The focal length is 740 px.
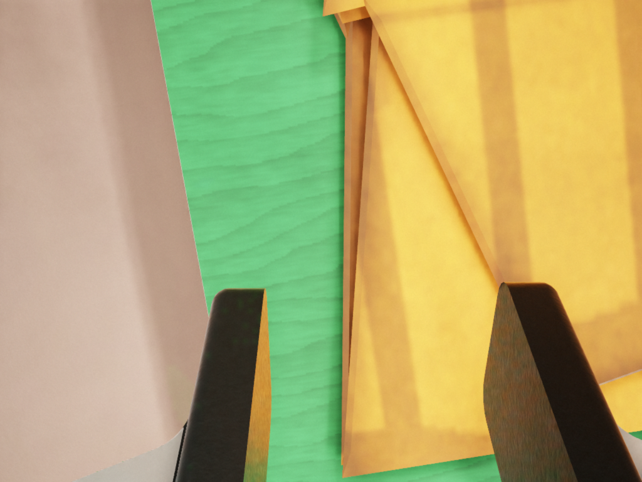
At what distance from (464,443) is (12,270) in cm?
15.0

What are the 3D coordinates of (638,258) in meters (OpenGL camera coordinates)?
(0.059, -0.003, -0.137)

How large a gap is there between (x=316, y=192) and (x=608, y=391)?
70mm

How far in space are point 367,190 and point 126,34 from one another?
0.377ft

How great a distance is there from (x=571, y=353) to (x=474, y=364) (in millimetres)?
68

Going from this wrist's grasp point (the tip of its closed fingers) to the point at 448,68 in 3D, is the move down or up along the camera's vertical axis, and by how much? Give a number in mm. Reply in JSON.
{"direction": "up", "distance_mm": 45}

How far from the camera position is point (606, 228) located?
13.7 centimetres

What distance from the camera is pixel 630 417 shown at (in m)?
0.146

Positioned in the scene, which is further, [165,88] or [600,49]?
[165,88]

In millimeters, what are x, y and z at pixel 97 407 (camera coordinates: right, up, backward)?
(-70, -52, -230)

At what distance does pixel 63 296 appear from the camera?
227 millimetres

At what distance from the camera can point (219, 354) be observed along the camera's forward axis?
0.258 feet

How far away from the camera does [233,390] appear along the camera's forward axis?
74mm

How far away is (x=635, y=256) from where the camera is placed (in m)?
0.137

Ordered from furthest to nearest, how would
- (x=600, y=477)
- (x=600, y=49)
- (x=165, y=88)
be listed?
(x=165, y=88), (x=600, y=49), (x=600, y=477)

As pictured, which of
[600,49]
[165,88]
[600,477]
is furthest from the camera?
[165,88]

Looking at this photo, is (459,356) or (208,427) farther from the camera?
(459,356)

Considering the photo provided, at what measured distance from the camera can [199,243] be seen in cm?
14.9

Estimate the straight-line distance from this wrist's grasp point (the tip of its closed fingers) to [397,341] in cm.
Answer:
4.7

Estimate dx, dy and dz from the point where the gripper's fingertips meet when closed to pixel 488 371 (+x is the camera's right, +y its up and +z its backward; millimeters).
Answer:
(14, -4, -1)

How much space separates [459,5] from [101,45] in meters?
0.126

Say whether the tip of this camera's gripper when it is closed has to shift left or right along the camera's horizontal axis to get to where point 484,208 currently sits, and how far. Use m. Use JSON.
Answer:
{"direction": "right", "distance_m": 0.022}

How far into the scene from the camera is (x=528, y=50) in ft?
0.436

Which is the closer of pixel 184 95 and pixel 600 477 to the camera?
pixel 600 477

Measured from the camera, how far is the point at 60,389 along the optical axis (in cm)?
23.0

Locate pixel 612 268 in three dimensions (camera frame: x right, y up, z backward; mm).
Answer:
(54, -5, -137)
